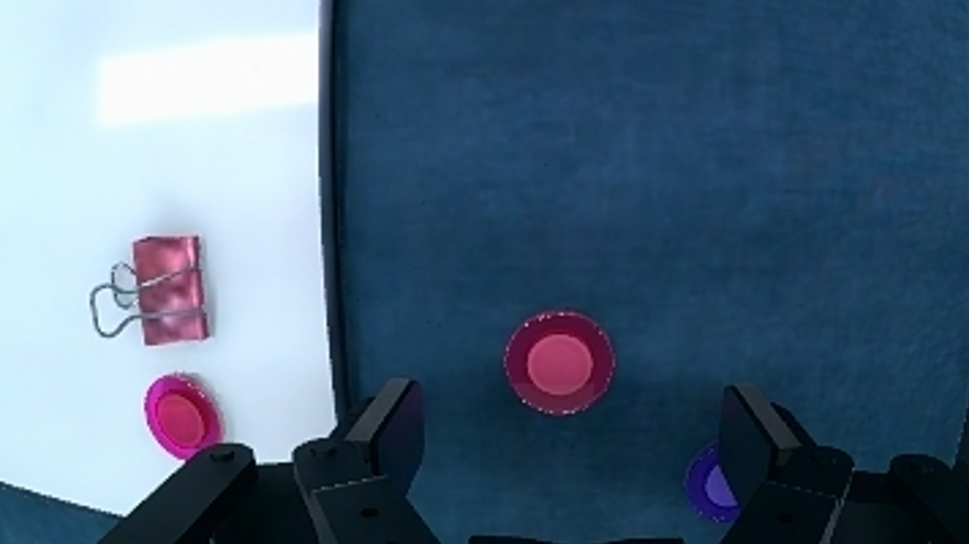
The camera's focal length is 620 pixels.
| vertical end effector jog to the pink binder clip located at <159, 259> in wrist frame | 0.037 metres up |
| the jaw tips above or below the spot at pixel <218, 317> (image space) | below |
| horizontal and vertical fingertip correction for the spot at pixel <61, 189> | 0.172 metres left, 0.060 metres up |
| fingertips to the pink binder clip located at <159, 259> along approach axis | 0.012 metres |
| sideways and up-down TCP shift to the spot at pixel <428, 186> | 0.040 metres left, 0.055 metres up |
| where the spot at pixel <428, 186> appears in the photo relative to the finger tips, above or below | above |
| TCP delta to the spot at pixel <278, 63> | 0.082 metres left, 0.091 metres up, 0.023 metres forward |
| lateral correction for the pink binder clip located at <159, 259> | left |
